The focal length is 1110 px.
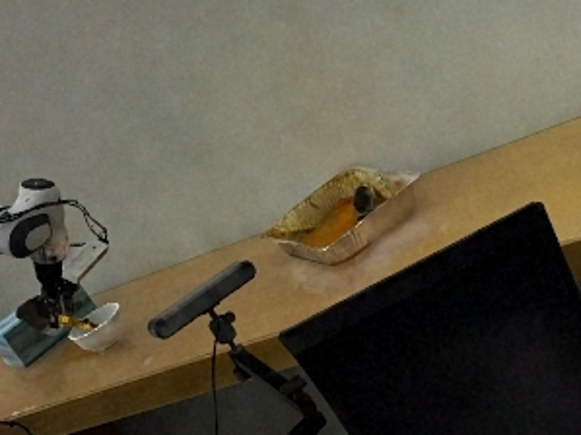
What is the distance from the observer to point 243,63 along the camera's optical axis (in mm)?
2496

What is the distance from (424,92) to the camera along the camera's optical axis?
7.862 ft

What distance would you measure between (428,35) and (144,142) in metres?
0.753

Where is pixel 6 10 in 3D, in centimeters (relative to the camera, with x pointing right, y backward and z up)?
(-65.1, -261.9, 47.6)

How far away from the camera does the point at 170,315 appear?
158.4 centimetres

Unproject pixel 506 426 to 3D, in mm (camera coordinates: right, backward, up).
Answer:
(365, -1864, -355)

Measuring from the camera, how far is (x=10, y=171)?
284.3 cm

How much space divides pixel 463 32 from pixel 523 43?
0.128 meters

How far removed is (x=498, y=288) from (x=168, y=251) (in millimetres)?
1232

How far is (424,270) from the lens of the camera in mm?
1691

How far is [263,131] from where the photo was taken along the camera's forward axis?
2.565 metres

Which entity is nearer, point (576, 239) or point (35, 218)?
point (576, 239)

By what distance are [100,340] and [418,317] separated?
941 mm

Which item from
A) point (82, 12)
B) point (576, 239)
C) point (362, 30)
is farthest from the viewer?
point (82, 12)

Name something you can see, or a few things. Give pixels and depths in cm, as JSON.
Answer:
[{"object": "foil tray", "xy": [335, 235], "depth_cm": 239.2}, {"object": "bowl", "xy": [96, 340], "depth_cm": 246.0}]

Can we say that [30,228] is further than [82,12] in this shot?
No

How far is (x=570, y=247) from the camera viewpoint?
183.6 cm

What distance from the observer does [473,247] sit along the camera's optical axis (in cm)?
168.6
